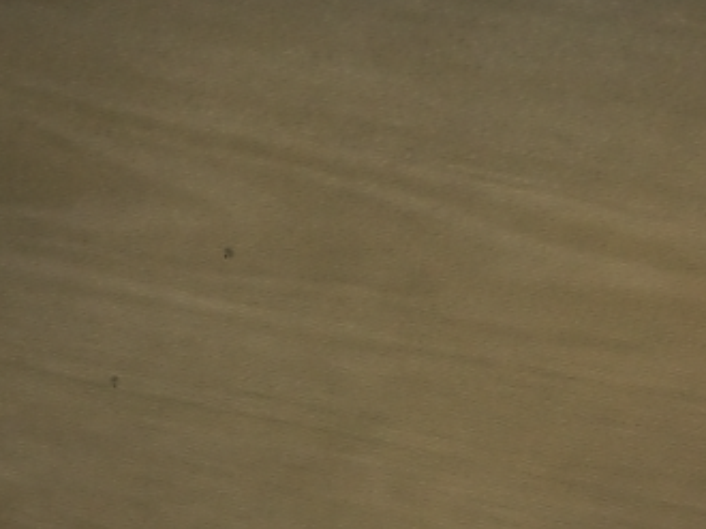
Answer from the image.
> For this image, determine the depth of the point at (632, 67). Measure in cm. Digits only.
60.8
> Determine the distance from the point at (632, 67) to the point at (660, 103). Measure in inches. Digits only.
1.0
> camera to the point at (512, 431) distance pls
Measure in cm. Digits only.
48.9
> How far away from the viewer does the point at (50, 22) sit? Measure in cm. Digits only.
66.4
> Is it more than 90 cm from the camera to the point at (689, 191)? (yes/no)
no
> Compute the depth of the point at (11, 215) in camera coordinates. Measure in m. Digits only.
0.581
